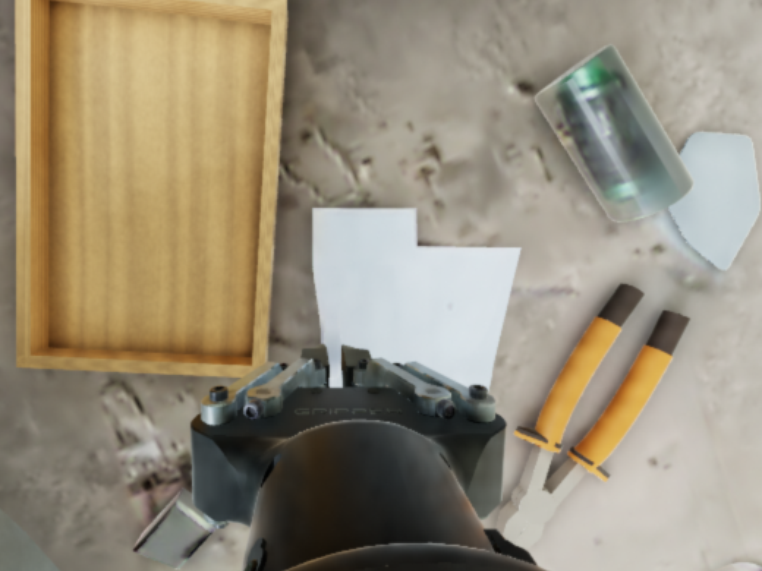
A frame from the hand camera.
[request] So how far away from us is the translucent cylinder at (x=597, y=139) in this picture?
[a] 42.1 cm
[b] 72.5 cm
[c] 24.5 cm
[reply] c
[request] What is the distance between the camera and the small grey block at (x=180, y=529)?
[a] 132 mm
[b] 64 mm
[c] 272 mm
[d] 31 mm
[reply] c
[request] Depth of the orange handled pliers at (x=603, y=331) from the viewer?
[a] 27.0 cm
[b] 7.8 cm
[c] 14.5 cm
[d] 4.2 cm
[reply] a
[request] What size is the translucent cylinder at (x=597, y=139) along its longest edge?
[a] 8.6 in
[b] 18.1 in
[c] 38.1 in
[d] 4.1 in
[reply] d
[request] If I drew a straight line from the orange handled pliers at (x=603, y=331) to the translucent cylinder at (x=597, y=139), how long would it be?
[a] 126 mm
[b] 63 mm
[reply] a
